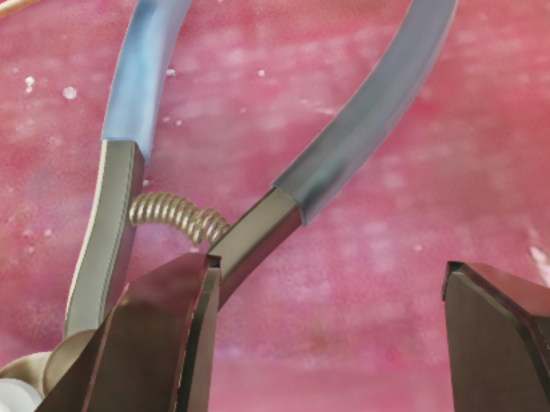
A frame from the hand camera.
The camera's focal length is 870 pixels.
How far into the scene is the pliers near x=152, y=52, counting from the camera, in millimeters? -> 240 millimeters
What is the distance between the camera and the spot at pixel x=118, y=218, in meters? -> 0.216 meters
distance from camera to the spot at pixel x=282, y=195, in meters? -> 0.214 meters
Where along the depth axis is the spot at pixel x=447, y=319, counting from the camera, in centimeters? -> 10.8 centimeters
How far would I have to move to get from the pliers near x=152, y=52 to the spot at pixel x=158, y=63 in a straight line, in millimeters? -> 3 millimeters
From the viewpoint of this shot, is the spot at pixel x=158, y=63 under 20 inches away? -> yes
